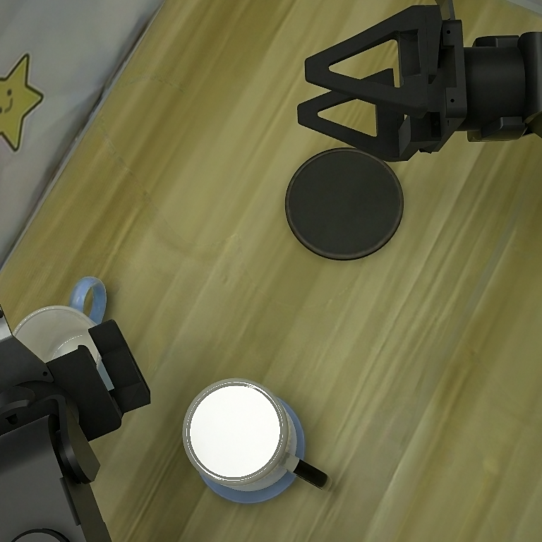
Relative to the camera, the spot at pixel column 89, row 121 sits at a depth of 96.8 centimetres.
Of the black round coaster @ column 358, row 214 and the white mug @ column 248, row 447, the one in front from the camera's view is the white mug.
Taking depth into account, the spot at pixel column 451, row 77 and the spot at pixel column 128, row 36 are 43.2 centimetres apart.
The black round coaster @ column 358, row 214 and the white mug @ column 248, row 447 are 25.5 centimetres apart.
